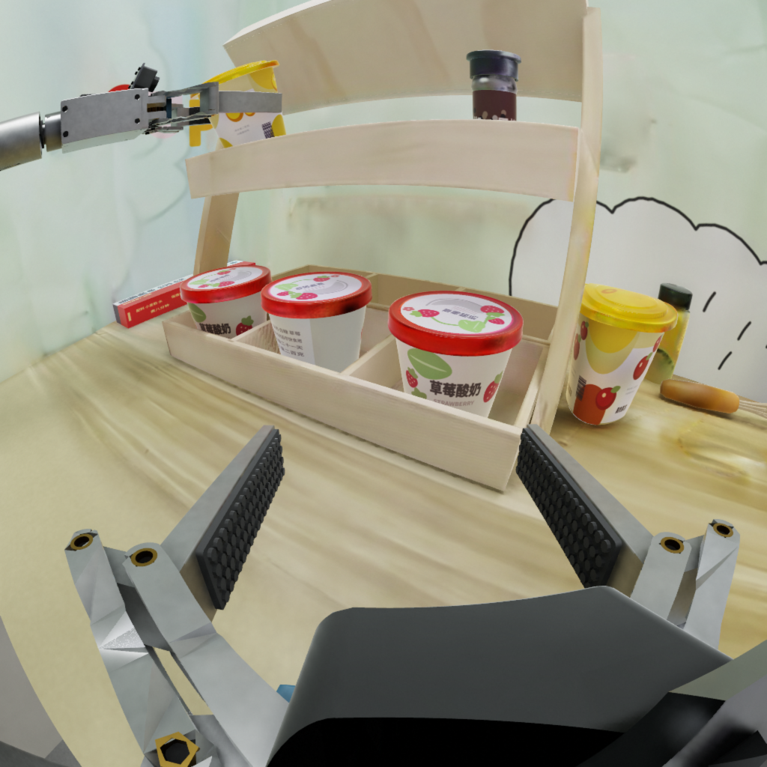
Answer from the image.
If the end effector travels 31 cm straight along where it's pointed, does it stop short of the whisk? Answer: no
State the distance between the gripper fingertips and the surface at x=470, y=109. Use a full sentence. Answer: Right now, the surface at x=470, y=109 is 43.6 cm from the gripper tips.
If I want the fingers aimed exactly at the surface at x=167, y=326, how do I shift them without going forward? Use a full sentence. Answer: The gripper is lined up with the surface at x=167, y=326 once it moves 25.6 cm left and 1.8 cm up.
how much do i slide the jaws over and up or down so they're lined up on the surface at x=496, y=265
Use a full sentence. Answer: To line the gripper up with the surface at x=496, y=265, it should move 14.1 cm right and 8.2 cm up.
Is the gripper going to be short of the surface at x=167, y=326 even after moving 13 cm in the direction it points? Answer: yes
